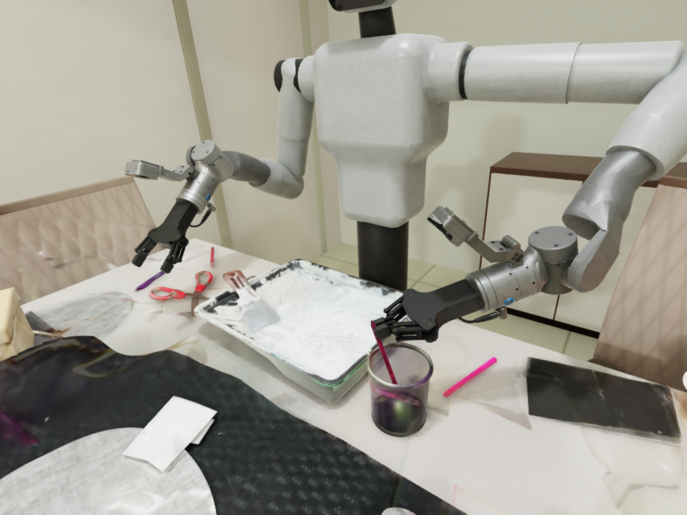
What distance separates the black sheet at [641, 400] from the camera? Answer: approx. 22 inches
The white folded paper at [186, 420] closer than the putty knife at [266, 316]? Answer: yes
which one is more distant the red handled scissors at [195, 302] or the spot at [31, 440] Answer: the red handled scissors at [195, 302]
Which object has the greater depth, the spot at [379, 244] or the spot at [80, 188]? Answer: the spot at [80, 188]
